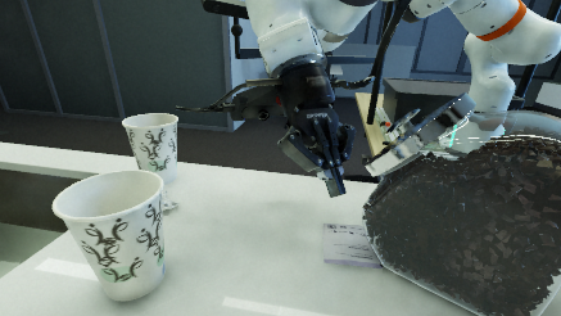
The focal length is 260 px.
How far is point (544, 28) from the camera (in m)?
0.643
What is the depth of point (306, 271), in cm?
31.3
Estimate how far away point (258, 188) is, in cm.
48.6
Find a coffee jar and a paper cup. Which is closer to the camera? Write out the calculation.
Coffee jar: pixel (493, 248), depth ≈ 23.1 cm
Paper cup: pixel (162, 131), depth ≈ 43.9 cm
Depths: 23.1 < 43.9
Answer: coffee jar
